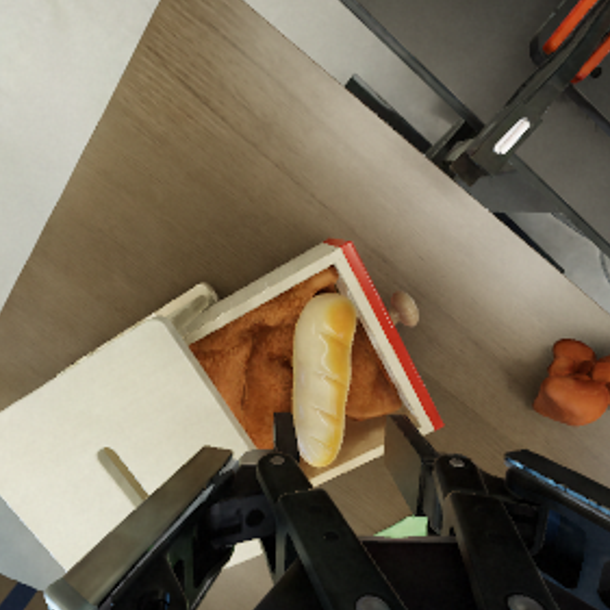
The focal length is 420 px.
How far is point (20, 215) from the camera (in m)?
1.03
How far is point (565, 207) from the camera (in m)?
0.26
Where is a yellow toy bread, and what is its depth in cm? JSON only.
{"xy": [322, 378], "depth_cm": 22.3}
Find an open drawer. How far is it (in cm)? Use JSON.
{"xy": [420, 404], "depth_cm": 22.6}
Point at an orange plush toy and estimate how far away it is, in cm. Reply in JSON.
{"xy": [582, 378], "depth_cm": 26.9}
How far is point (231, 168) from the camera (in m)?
0.28
